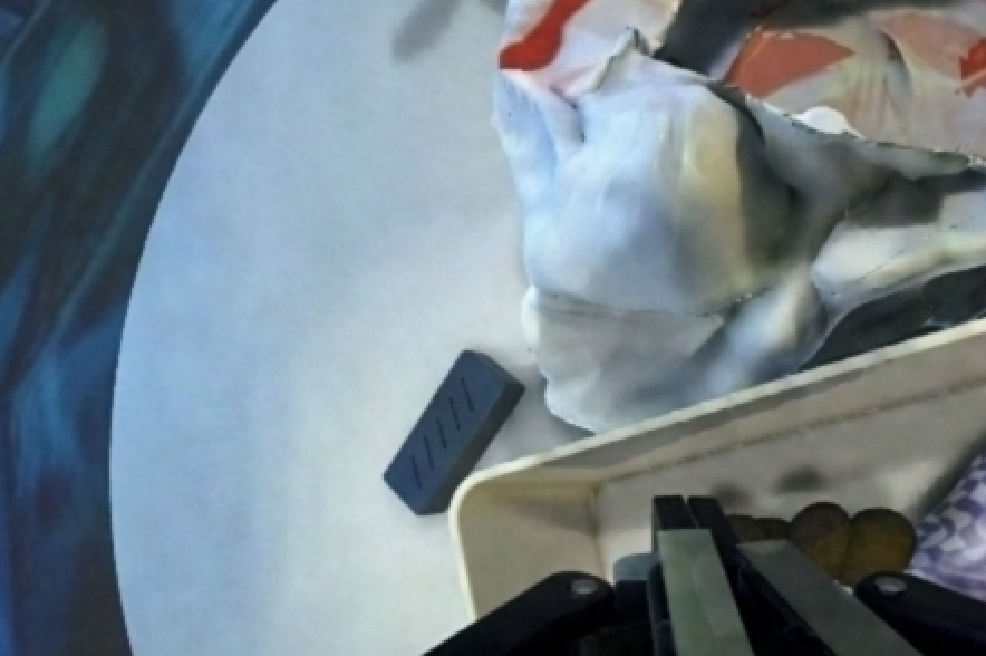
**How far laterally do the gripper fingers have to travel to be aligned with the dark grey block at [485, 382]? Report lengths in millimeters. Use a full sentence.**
The lateral move that lines the hand up with the dark grey block at [485, 382] is 83 millimeters to the left.

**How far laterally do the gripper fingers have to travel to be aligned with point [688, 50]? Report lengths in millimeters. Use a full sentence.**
The lateral move that lines the hand up with point [688, 50] is 57 millimeters to the right.

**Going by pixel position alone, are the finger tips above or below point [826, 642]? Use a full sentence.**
The finger tips appear above point [826, 642] in the image.

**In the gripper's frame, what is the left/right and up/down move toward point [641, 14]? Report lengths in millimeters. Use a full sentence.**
The gripper should go 8 millimeters to the right and 173 millimeters up.

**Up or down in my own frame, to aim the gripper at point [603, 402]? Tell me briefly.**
Shift down.

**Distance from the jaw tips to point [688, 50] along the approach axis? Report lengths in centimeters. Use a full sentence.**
The fingertips would come level with point [688, 50] after a forward move of 36.4 centimeters.

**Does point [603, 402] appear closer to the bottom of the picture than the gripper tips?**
No.

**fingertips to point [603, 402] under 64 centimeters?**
Yes.

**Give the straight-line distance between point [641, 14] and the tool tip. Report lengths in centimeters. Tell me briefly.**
Point [641, 14] lies roughly 27.6 centimeters from the fingertips.

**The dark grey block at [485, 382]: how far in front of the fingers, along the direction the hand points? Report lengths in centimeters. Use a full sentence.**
The gripper's remaining advance to be level with the dark grey block at [485, 382] is 32.8 centimeters.

